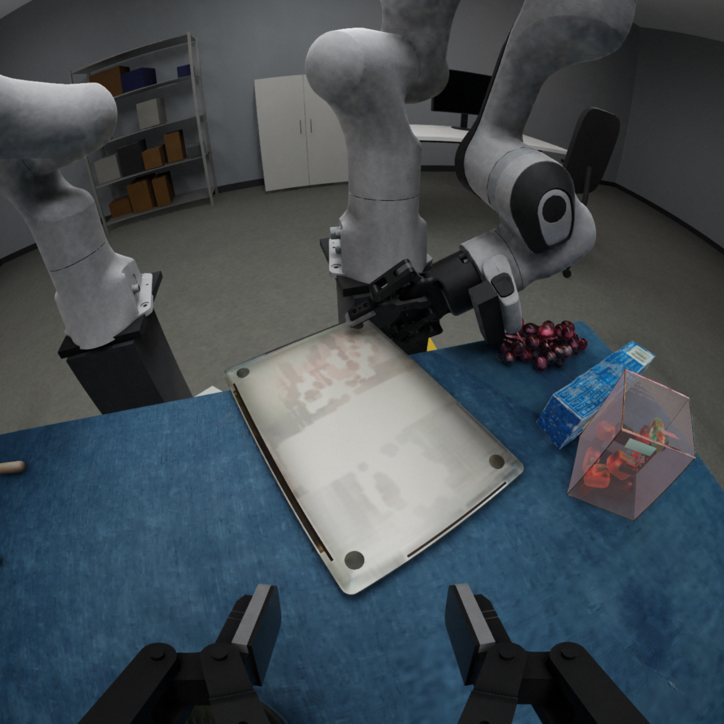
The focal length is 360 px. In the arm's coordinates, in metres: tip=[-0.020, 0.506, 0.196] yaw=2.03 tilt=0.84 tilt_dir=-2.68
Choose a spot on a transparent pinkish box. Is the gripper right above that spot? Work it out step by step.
Transparent pinkish box: pixel (651, 413)
Spot straight below the gripper: (364, 630)
Gap right in the picture: about 0.248 m
Gap up in the picture: about 0.120 m
Picture right, in the arm's axes = (cos(yaw), sin(yaw)) = (cos(2.03), sin(2.03)) = (-0.443, 0.896)
Picture up, in the arm's axes = (-sin(yaw), cos(yaw)) = (-0.896, -0.443)
Move = gap right * picture right + gap up * picture up = 0.248 * (-0.443, 0.896) + 0.120 * (-0.896, -0.443) = (-0.217, 0.169) m
New position = tip + move = (-0.020, 0.506) + (-0.217, 0.169) = (-0.237, 0.675) m
Distance to move = sqrt((-0.217)^2 + 0.169^2) = 0.275 m
Lined up (within 0.02 m)? 0.275 >= 0.02, so no
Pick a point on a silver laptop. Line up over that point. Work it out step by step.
Silver laptop: pixel (314, 424)
Spot straight below the gripper: (364, 630)
Gap right in the picture: about -0.049 m
Gap up in the picture: about 0.198 m
Picture right, in the arm's axes = (cos(yaw), sin(yaw)) = (cos(2.03), sin(2.03)) = (-0.443, 0.896)
Picture up, in the arm's axes = (-sin(yaw), cos(yaw)) = (-0.896, -0.443)
Move = gap right * picture right + gap up * picture up = -0.049 * (-0.443, 0.896) + 0.198 * (-0.896, -0.443) = (-0.156, -0.132) m
New position = tip + move = (-0.020, 0.506) + (-0.156, -0.132) = (-0.176, 0.374) m
Distance to move = sqrt((-0.156)^2 + (-0.132)^2) = 0.204 m
Lined up before moving (within 0.02 m)? 0.204 >= 0.02, so no
